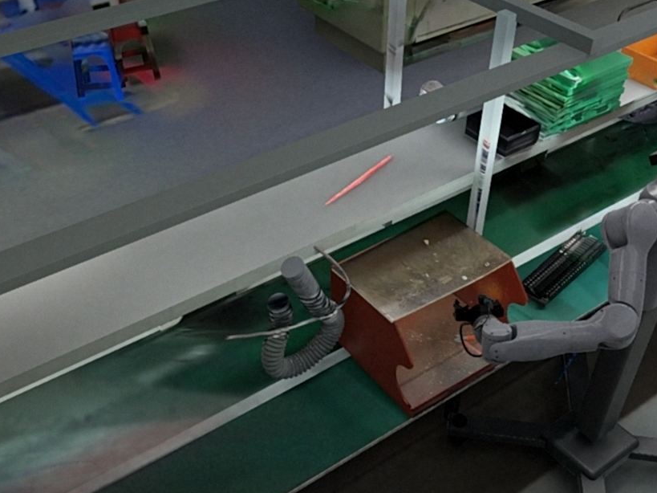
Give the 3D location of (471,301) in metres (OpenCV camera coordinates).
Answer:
(0.472, 0.182, 2.510)

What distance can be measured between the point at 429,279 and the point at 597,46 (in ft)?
2.496

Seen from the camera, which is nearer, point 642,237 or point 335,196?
point 642,237

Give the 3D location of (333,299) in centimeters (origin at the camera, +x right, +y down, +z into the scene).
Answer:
(1.4, 16.2, 233.2)

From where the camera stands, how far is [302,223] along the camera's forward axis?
6.990 ft

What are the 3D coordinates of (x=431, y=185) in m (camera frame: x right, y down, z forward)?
(0.305, -0.179, 2.270)

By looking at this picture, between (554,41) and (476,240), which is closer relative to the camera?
(476,240)

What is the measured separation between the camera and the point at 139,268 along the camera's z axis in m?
1.984

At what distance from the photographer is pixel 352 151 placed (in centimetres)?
156.1

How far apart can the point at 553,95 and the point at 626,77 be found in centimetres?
30.3

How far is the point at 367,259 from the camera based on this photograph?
89.61 inches

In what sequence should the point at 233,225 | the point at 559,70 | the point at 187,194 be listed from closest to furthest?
the point at 187,194 < the point at 559,70 < the point at 233,225

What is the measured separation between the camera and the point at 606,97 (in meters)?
2.543

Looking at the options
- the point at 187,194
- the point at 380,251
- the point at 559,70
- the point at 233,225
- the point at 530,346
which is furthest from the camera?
the point at 380,251

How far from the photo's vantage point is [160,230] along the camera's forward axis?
137.2 cm

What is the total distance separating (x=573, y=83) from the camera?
239.7cm

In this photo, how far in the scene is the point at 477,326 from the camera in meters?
2.088

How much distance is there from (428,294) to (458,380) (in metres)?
0.319

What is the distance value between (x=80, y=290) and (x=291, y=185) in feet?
2.276

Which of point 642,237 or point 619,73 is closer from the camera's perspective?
point 642,237

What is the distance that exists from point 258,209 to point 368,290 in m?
0.391

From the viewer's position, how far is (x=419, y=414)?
220.0 centimetres

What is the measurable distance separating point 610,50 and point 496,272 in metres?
0.734
